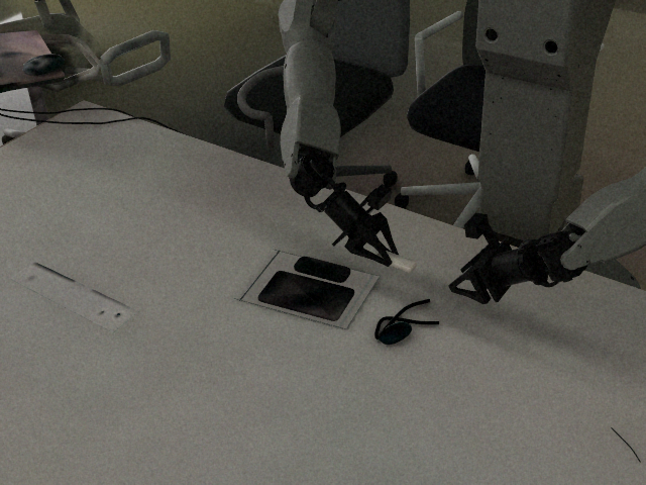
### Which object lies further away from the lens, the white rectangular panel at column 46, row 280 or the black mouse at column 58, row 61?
the black mouse

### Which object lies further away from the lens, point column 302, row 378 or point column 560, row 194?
point column 560, row 194

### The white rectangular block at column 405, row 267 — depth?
1.68 meters

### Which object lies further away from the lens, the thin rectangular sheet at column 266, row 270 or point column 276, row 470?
the thin rectangular sheet at column 266, row 270

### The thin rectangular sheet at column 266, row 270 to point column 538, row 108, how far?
0.64 meters

